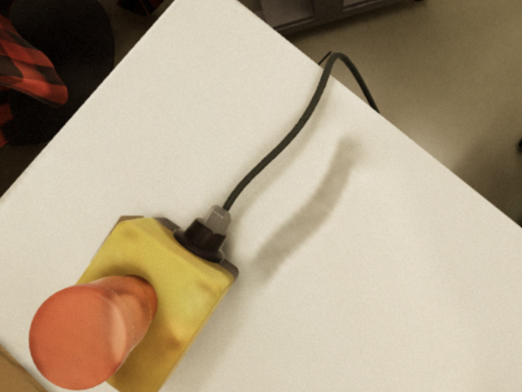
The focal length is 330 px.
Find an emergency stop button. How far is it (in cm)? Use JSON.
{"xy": [119, 331], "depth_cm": 12.8}
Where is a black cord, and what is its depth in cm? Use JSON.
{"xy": [343, 57], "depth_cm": 22.9}
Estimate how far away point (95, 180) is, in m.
0.234
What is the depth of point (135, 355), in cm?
16.7
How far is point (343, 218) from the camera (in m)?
0.229
